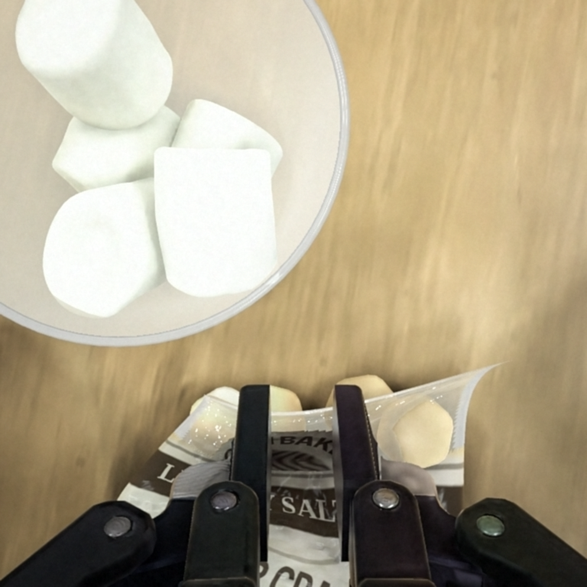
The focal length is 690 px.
[INFO] distance camera to the marshmallow near 90,37: 15.0 cm
[INFO] distance the point at 27,578 to the point at 423,137: 15.5 cm
[INFO] the point at 339,27 camera depth: 20.8 cm
